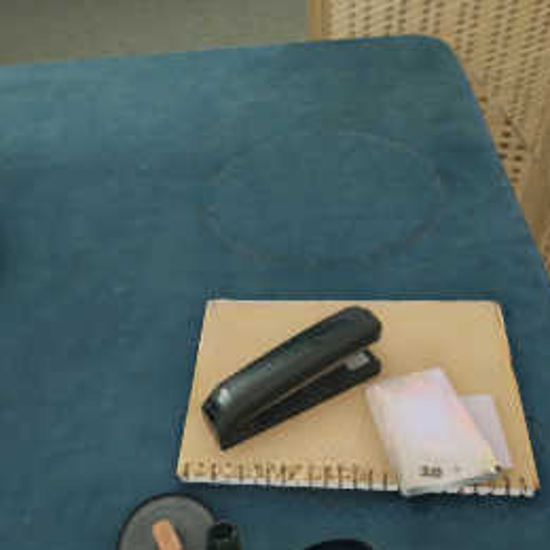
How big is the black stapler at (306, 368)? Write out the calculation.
Actual size ≈ 12.3 cm
Edges: (203, 420), (382, 331)
Apparent size = √((382 - 203)² + (420 - 331)²) = 200 px
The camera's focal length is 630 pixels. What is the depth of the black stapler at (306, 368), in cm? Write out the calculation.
Depth = focal length · actual size / apparent size = 630 · 12.3 / 200 = 38.7 cm
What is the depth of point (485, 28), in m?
0.81
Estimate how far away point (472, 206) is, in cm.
55.3
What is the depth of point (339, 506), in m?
0.36
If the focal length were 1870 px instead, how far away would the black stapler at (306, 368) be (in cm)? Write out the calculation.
Depth = focal length · actual size / apparent size = 1870 · 12.3 / 200 = 115.0 cm
